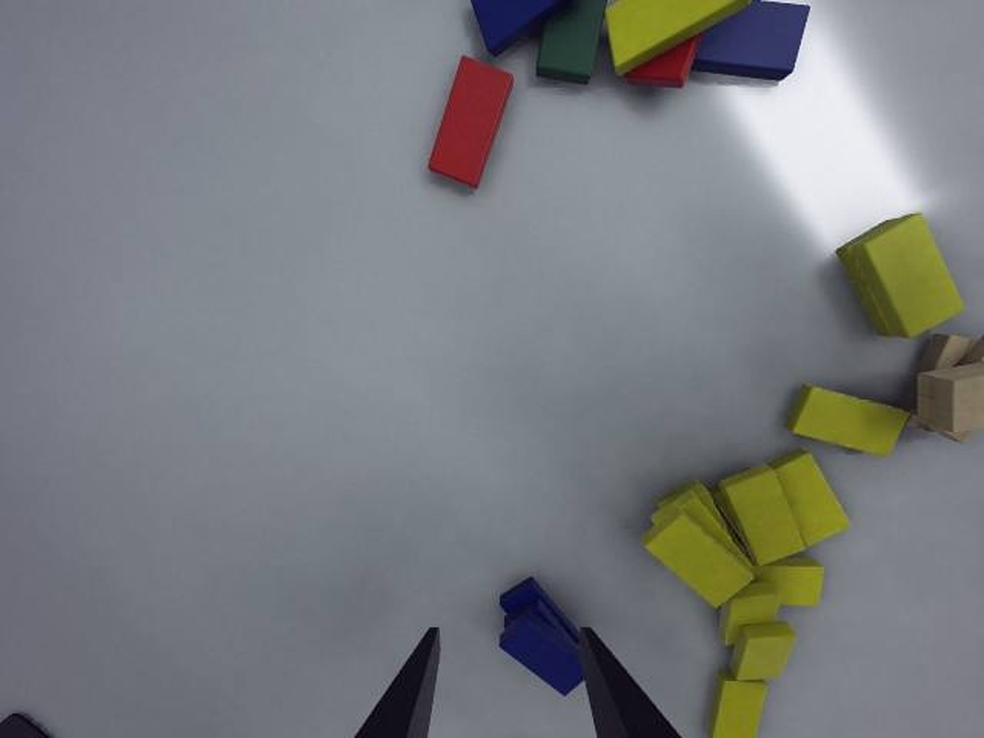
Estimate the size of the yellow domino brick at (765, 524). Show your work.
True size ~ 4.2 cm
Edges: (744, 472), (779, 557)
Apparent size = sqrt((779 - 744)**2 + (557 - 472)**2) = 92 px
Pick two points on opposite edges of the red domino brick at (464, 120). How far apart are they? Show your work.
True size ~ 2.2 cm
Edges: (444, 113), (497, 132)
Apparent size = sqrt((497 - 444)**2 + (132 - 113)**2) = 56 px
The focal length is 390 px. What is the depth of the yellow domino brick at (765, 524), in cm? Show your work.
Distance = focal length * true size / apparent size = 390 * 4.2 / 92 = 17.8 cm
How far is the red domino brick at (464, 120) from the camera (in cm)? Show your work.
Distance = focal length * true size / apparent size = 390 * 2.2 / 56 = 15.3 cm
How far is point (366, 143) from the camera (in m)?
0.162
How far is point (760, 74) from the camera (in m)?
0.144
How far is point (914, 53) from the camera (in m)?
0.143
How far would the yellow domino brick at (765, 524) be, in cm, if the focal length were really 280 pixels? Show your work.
Distance = focal length * true size / apparent size = 280 * 4.2 / 92 = 12.8 cm
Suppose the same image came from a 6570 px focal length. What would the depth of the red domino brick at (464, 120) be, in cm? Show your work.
Distance = focal length * true size / apparent size = 6570 * 2.2 / 56 = 258.1 cm
